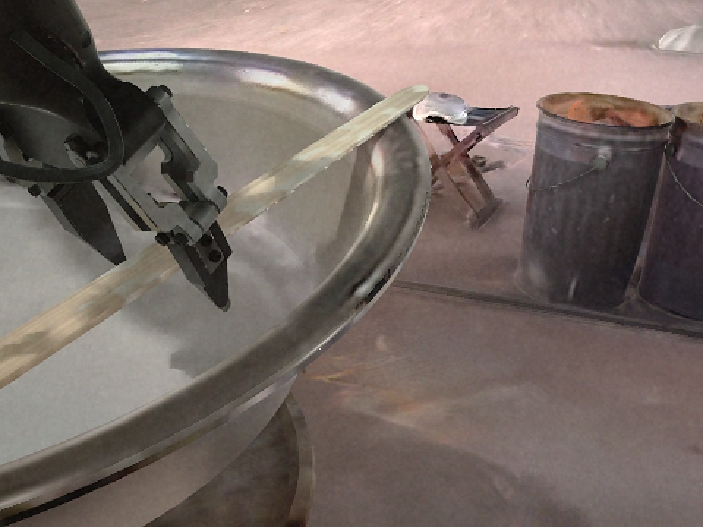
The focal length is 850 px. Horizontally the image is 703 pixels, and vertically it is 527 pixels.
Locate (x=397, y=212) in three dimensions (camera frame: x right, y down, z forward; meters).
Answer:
(0.023, -0.025, 0.420)

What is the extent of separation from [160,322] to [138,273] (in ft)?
0.48

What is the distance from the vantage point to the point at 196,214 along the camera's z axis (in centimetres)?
32.7

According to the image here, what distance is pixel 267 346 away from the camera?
336 millimetres

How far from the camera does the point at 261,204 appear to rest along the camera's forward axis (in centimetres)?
43.3

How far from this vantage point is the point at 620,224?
1.94m

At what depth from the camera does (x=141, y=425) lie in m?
0.30

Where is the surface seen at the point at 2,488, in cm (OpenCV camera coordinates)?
(-11.6, 7.5, 28.1)

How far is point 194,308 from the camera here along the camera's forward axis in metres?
0.55

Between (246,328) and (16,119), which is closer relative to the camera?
(16,119)

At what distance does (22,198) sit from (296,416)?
11.98 inches

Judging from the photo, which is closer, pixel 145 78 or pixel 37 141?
pixel 37 141

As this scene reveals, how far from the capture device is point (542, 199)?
1990 millimetres

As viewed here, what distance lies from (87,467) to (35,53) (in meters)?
0.14

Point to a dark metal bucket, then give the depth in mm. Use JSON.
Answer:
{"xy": [577, 245], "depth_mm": 1967}

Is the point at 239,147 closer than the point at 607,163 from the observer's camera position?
Yes

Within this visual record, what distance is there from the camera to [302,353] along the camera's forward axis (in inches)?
13.11

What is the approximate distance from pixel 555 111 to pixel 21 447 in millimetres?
1859
